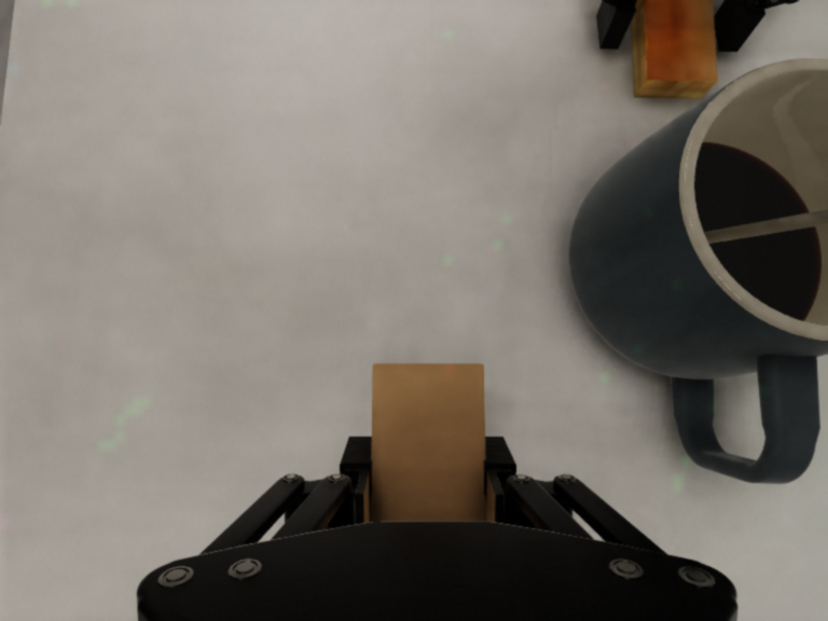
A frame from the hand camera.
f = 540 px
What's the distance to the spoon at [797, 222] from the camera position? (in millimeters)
156mm
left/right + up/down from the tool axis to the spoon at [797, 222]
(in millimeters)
Right: 108mm / up: 69mm
